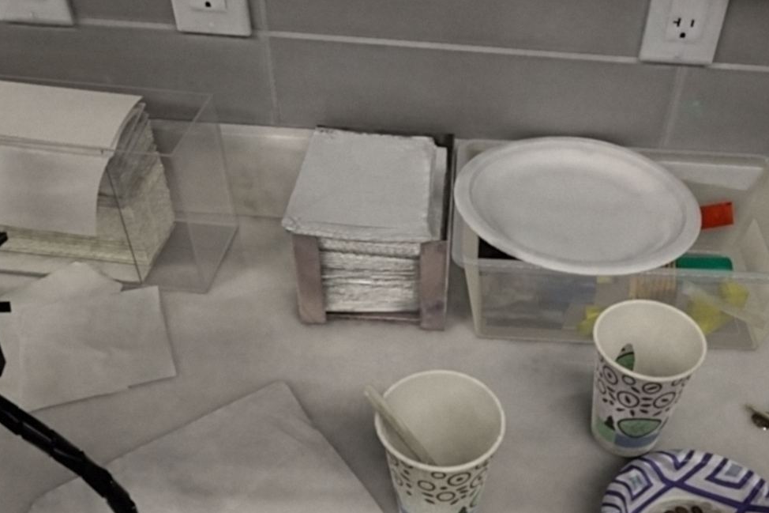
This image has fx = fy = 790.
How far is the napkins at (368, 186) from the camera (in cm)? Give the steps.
Actual size ~ 12.1 cm
Edges: (297, 180), (433, 192)
Size in pixels = sqrt((433 - 297)**2 + (192 - 180)**2) = 137 px
Depth = focal length * actual size / size in pixels = 790 * 12.1 / 137 = 69.8 cm
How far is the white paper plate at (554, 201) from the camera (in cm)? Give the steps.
Actual size ~ 22.5 cm
Edges: (454, 185), (700, 226)
Size in pixels = sqrt((700 - 454)**2 + (226 - 185)**2) = 249 px
Depth = focal length * actual size / size in pixels = 790 * 22.5 / 249 = 71.4 cm
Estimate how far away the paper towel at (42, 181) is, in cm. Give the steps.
Actual size ~ 7.5 cm
Edges: (37, 229), (46, 145)
Size in pixels = sqrt((46 - 37)**2 + (229 - 145)**2) = 84 px
Depth = focal length * actual size / size in pixels = 790 * 7.5 / 84 = 70.5 cm
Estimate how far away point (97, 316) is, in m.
0.744
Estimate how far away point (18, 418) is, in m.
0.373
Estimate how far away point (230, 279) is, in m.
0.802
